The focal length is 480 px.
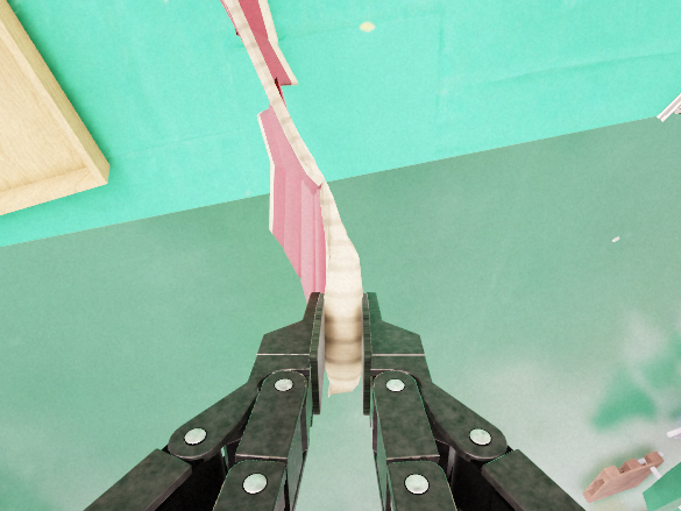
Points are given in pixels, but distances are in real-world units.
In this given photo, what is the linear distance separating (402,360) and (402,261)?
68.97 inches

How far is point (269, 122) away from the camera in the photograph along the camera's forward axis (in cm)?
41.1

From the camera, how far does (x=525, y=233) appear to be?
1.94m

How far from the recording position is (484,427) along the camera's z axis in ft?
0.32

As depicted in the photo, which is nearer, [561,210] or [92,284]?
[92,284]

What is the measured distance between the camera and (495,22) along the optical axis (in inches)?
22.81

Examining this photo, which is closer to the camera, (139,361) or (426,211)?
(426,211)

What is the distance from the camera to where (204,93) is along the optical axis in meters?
0.55

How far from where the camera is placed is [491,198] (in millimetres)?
1758

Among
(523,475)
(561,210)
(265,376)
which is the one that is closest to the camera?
(523,475)

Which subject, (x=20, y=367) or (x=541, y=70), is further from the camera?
(x=20, y=367)

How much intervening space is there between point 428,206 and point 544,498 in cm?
165.9

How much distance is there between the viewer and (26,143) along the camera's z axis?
0.53m

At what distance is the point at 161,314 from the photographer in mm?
1707

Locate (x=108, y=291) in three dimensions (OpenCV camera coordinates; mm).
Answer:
(-758, 118, 1576)

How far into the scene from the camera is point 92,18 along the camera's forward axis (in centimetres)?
47.1

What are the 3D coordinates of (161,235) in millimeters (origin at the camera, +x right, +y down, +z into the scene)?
(-553, -61, 1486)

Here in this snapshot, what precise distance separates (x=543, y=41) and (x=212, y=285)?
1.34m

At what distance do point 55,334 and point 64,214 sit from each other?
4.116 ft

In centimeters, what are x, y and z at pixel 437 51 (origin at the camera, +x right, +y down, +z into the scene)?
(11.9, -25.0, 58.5)

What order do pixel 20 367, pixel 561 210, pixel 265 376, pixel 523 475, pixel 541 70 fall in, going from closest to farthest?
pixel 523 475 → pixel 265 376 → pixel 541 70 → pixel 20 367 → pixel 561 210

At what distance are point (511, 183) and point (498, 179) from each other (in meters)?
0.06

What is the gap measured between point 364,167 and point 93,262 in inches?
45.25
